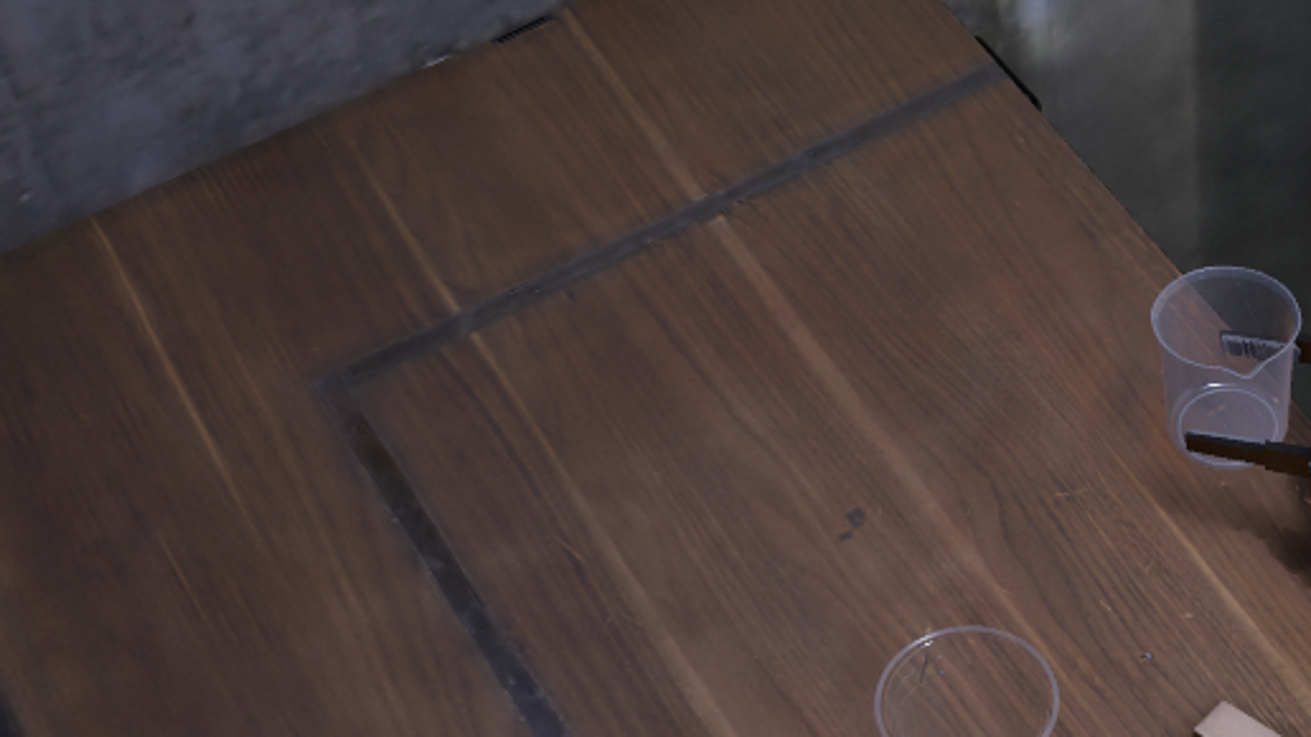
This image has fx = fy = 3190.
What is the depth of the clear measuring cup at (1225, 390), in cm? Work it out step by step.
Physical size ≈ 11.4 cm
Endpoints: (1225, 267), (1225, 470)
Size in the image = 470 - 267 = 203 px
Distance = focal length × physical size / size in the image = 3190 × 11.4 / 203 = 179.1 cm
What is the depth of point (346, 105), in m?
2.123
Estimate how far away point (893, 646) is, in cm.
179.1
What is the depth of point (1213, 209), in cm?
265.8
